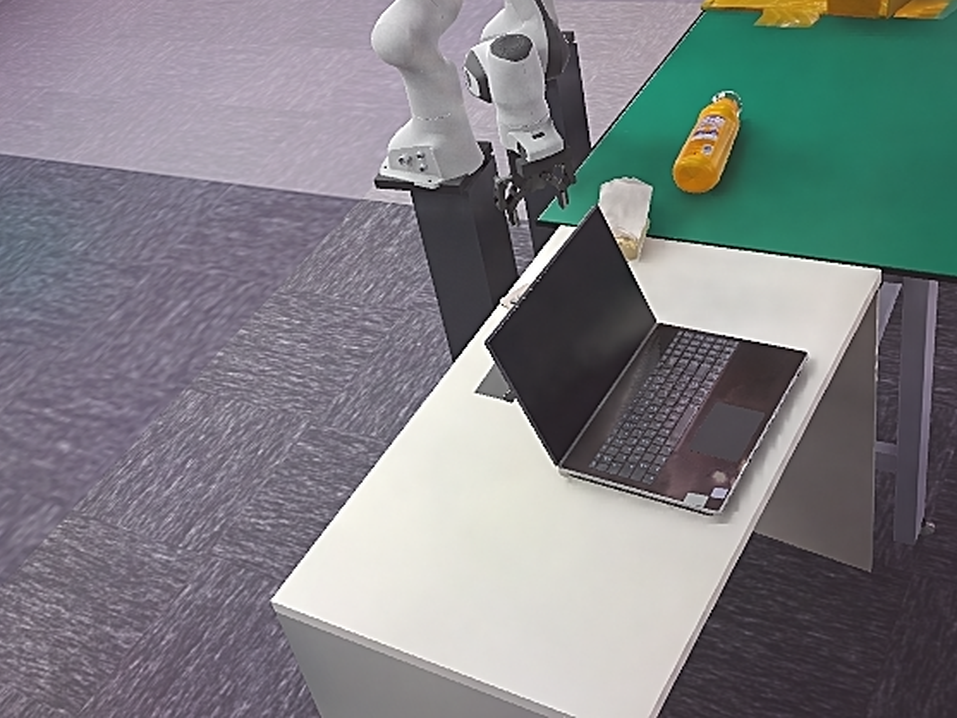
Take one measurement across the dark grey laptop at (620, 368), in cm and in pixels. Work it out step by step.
Real span ≈ 41.5 cm
Edge pixels: (519, 297), (750, 460)
Span in pixels = sqrt((750 - 519)^2 + (460 - 297)^2) = 283 px
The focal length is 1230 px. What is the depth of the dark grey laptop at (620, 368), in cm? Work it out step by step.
Distance from the camera = focal length * real span / span in pixels = 1230 * 41.5 / 283 = 180.4 cm
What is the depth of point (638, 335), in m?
2.041
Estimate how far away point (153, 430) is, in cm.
344.1
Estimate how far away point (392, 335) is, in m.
3.510
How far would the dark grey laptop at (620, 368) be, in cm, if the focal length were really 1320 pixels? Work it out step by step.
Distance from the camera = focal length * real span / span in pixels = 1320 * 41.5 / 283 = 193.6 cm
